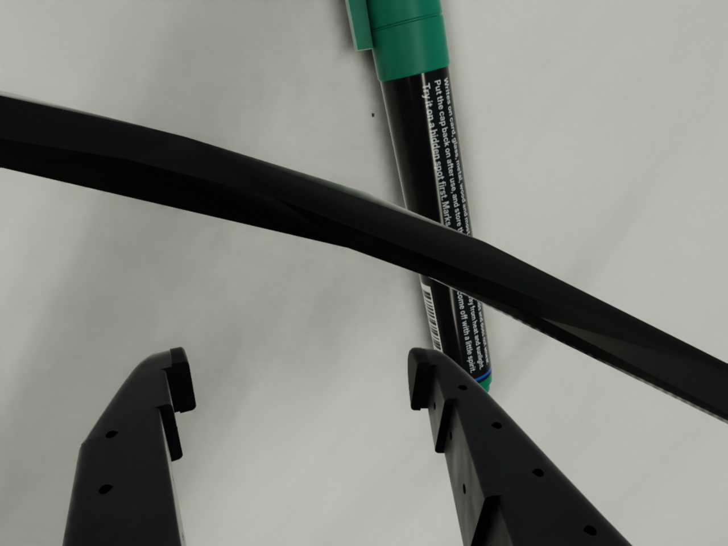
[request] Could you estimate how far the marker at column 430, row 136 is from the camera?
[reply] 11.9 cm.
[request] Can you tell how far the point at column 549, row 223 is from the camera?
[reply] 15.2 cm.
[request] From the camera, how far is the point at column 677, row 144?
[reply] 14.9 cm.
